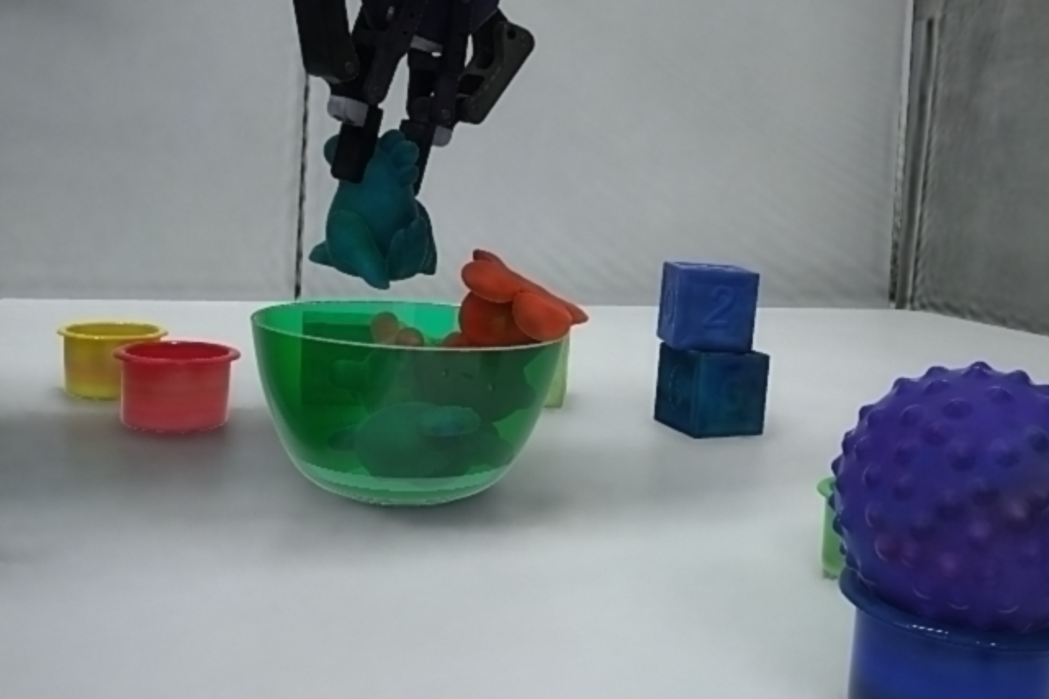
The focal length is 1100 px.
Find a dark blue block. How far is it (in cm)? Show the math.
Position in the image: (722, 410)
Opposite edges: (656, 388), (765, 398)
Span in pixels = sqrt((765 - 656)^2 + (398 - 388)^2) = 109 px
Actual span ≈ 7.4 cm
Distance = focal length * actual span / span in pixels = 1100 * 7.4 / 109 = 74.7 cm
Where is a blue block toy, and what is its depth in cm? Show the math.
Position in the image: (707, 295)
Opposite edges: (704, 350), (711, 263)
Span in pixels = sqrt((711 - 704)^2 + (350 - 263)^2) = 87 px
Actual span ≈ 5.9 cm
Distance = focal length * actual span / span in pixels = 1100 * 5.9 / 87 = 74.6 cm
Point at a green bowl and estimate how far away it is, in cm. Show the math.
Position in the image: (319, 408)
Opposite edges: (267, 403), (544, 403)
Span in pixels = 544 - 267 = 277 px
Actual span ≈ 12.7 cm
Distance = focal length * actual span / span in pixels = 1100 * 12.7 / 277 = 50.4 cm
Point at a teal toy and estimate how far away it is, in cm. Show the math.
Position in the image: (400, 238)
Opposite edges: (365, 281), (418, 148)
Span in pixels = sqrt((418 - 365)^2 + (281 - 148)^2) = 143 px
Actual span ≈ 6.8 cm
Distance = focal length * actual span / span in pixels = 1100 * 6.8 / 143 = 52.3 cm
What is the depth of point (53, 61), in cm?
104.9
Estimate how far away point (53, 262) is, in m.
1.07
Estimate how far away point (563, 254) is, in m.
1.35
